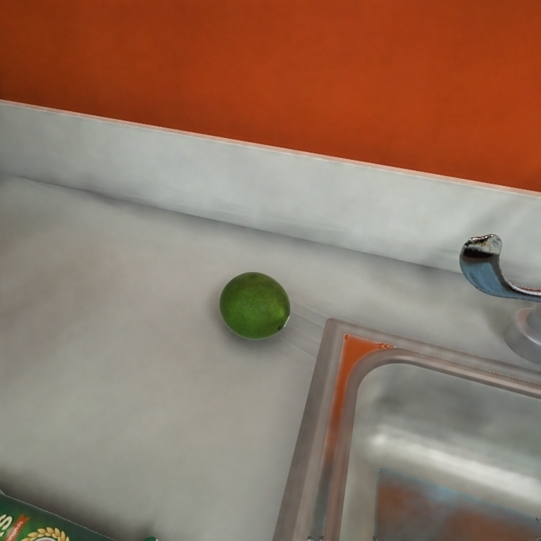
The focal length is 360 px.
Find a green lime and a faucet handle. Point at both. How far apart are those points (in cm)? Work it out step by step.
Green lime: at (251, 310), depth ≈ 28.5 cm
Faucet handle: at (473, 253), depth ≈ 28.0 cm
Difference across the image ≈ 17.8 cm
Depth difference = 28.5 - 28.0 = 0.5 cm
Total distance = sqrt(difference across the image^2 + depth difference^2) = sqrt(17.8^2 + 0.5^2) = 17.8 cm
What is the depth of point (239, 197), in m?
0.442
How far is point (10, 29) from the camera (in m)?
0.414
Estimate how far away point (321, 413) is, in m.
0.268
